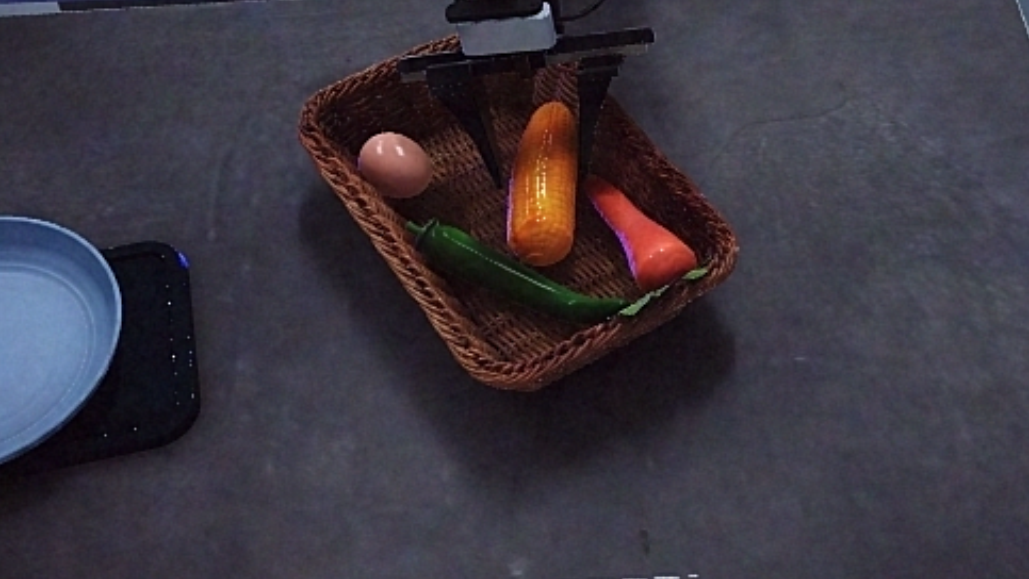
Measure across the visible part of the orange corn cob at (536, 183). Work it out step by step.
Actual span: about 4.4 cm
Edges: (509, 182), (574, 185)
Span in pixels = sqrt((574 - 509)^2 + (185 - 182)^2) = 65 px
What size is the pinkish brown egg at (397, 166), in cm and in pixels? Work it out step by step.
Actual span: about 5.3 cm
Edges: (364, 143), (425, 187)
Span in pixels = sqrt((425 - 364)^2 + (187 - 143)^2) = 75 px
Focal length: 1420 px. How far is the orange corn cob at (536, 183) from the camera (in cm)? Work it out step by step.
Distance from the camera = focal length * actual span / span in pixels = 1420 * 4.4 / 65 = 96.1 cm
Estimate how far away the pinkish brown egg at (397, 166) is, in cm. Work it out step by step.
Distance from the camera = focal length * actual span / span in pixels = 1420 * 5.3 / 75 = 100.3 cm
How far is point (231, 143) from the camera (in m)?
1.048
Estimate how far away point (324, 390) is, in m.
0.912
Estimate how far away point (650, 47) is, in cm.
111.4
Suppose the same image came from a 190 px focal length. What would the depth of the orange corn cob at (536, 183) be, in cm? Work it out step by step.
Distance from the camera = focal length * actual span / span in pixels = 190 * 4.4 / 65 = 12.9 cm
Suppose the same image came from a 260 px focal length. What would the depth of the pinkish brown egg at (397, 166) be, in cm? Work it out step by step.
Distance from the camera = focal length * actual span / span in pixels = 260 * 5.3 / 75 = 18.4 cm
